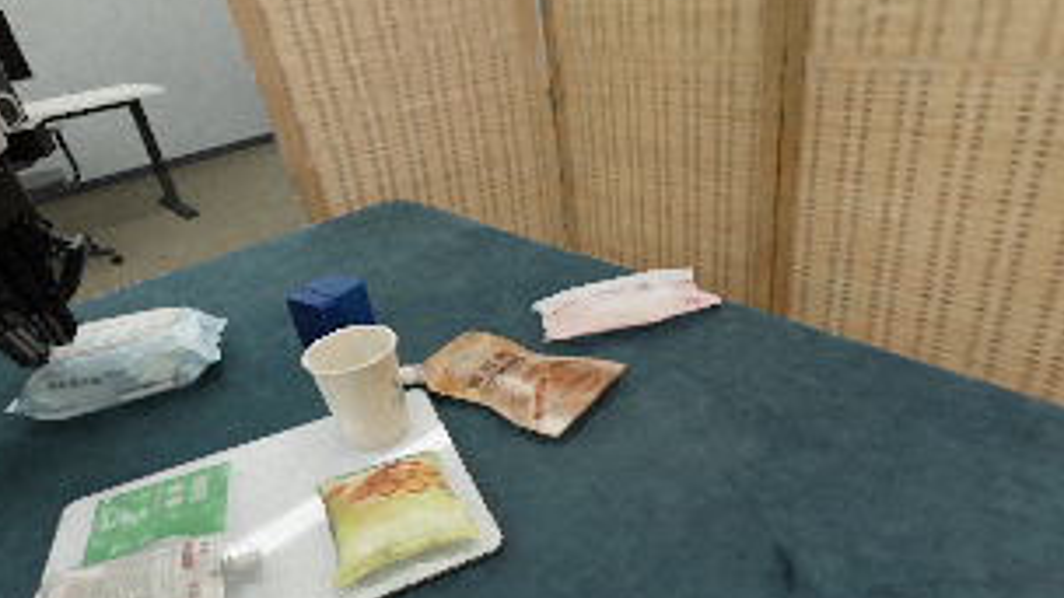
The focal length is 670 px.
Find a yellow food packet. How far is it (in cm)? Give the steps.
Location: (418, 494)
Edges: (329, 534), (450, 489)
Apparent size = √((450 - 329)² + (534 - 489)²) = 129 px
Actual size ≈ 8.5 cm
Depth = focal length · actual size / apparent size = 670 · 8.5 / 129 = 44.1 cm
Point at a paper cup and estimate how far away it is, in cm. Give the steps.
Location: (376, 421)
Edges: (339, 331), (396, 443)
Apparent size = √((396 - 339)² + (443 - 331)²) = 126 px
Actual size ≈ 10.4 cm
Depth = focal length · actual size / apparent size = 670 · 10.4 / 126 = 55.3 cm
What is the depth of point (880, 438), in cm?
48.5
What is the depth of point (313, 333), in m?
0.698
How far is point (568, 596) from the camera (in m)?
0.401
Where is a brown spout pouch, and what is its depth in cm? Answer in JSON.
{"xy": [516, 379], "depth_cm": 57.9}
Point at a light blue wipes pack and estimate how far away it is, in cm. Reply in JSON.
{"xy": [127, 361], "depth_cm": 64.7}
